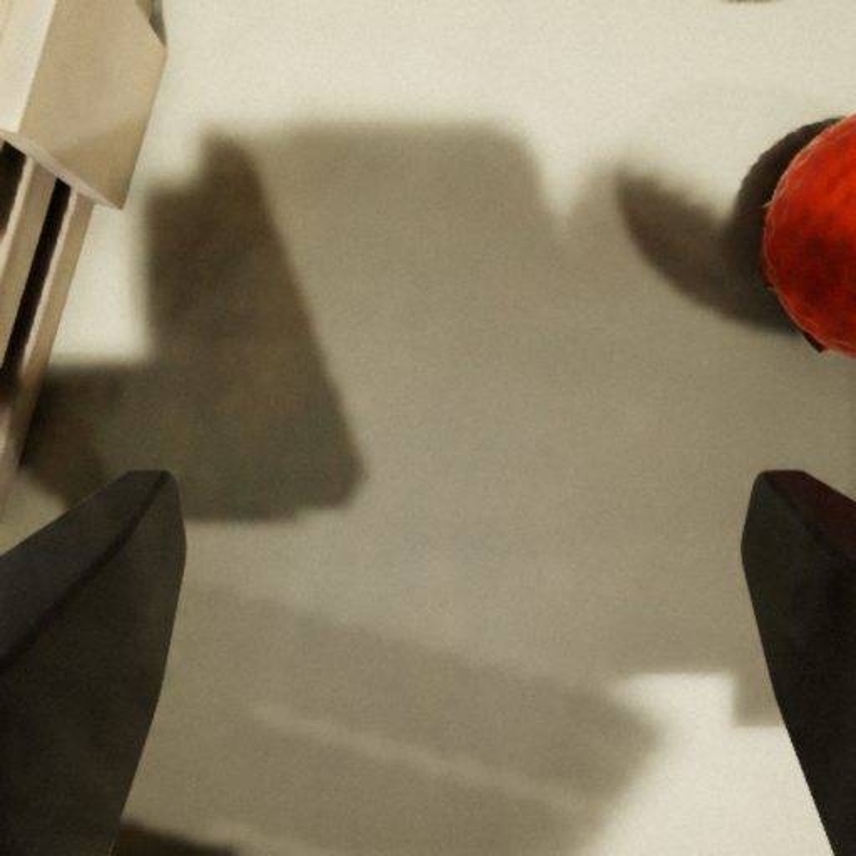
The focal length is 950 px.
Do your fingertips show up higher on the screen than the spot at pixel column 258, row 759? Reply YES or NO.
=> YES
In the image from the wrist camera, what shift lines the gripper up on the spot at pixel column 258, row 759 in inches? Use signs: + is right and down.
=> (-1.4, 3.5)
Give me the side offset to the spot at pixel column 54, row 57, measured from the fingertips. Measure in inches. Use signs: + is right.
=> -2.1
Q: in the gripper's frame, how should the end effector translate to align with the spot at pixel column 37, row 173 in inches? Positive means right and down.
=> (-2.5, -0.5)
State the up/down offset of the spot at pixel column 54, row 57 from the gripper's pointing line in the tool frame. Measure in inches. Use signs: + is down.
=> -1.3
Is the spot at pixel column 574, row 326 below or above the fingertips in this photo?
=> above
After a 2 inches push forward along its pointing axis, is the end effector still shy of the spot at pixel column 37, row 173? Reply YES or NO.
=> YES
